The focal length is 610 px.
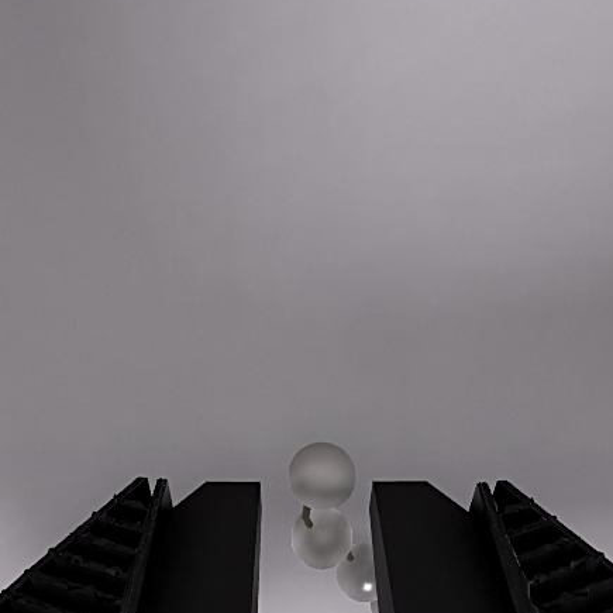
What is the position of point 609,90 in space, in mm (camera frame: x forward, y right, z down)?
(73, 34, -24)

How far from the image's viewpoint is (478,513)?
0.087 meters

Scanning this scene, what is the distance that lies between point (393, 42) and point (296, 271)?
2.9 cm

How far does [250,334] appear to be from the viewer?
0.088 metres

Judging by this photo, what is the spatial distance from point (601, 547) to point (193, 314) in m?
0.098

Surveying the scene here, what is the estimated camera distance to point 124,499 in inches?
3.33

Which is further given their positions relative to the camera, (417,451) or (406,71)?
(417,451)

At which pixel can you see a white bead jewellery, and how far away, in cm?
(330, 467), 9.4 cm

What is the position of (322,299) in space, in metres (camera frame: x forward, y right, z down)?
(0.086, 0.002, -0.001)

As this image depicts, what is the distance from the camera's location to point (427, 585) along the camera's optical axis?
80 millimetres

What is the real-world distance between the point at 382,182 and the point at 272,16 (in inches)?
0.86

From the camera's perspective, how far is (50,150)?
73 mm

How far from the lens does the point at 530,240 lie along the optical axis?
83 millimetres

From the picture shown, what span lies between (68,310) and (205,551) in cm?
3.9

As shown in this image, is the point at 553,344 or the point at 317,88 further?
the point at 553,344

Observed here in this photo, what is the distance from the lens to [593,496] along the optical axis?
0.113 meters

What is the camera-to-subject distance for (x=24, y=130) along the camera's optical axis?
71mm
